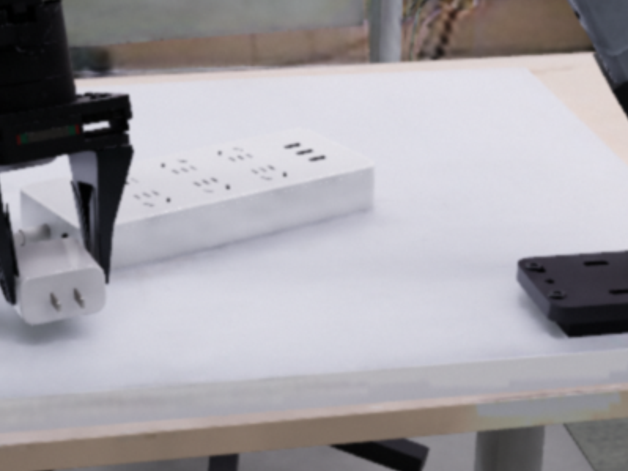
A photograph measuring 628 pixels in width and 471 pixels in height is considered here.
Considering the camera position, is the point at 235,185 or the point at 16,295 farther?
the point at 235,185

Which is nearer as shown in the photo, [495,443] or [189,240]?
[189,240]

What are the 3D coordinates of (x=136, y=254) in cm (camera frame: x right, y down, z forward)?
(-10.4, 1.1, 114.6)

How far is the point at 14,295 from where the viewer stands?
1041 mm

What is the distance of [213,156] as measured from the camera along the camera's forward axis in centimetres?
123.9

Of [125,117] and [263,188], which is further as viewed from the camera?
[263,188]

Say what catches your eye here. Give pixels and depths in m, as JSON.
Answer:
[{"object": "white wall charger plug", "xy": [51, 285], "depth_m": 1.037}, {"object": "white power strip", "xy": [197, 210], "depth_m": 1.162}]

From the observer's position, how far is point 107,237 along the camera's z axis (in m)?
1.05

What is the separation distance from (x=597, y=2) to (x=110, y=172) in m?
0.27

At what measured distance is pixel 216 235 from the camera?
1176mm

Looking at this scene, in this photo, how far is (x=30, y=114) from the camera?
1.01 metres

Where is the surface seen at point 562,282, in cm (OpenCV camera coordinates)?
(13.8, 2.6, 109.1)

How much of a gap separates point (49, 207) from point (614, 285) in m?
0.33

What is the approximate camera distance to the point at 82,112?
102.4cm

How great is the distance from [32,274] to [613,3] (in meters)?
0.34

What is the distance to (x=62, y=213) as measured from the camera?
1.14m

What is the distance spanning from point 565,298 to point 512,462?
0.47 meters

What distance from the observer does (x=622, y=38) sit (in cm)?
102.7
